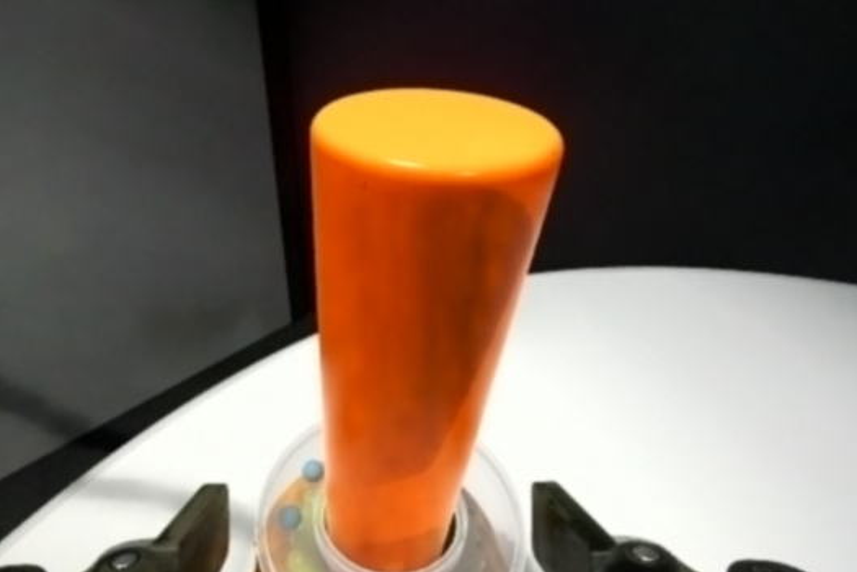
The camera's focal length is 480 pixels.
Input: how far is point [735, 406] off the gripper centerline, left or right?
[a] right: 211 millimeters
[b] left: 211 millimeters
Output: [a] right: 211 millimeters
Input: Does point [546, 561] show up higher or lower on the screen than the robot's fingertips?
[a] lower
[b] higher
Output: [a] lower
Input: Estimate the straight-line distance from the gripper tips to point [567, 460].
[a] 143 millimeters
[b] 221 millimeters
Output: [a] 143 millimeters
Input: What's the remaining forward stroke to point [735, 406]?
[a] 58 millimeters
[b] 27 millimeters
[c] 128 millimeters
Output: [c] 128 millimeters
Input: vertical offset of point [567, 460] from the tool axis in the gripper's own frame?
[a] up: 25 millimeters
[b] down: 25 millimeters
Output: [b] down: 25 millimeters
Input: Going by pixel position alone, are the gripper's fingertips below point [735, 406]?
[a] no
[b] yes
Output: [b] yes
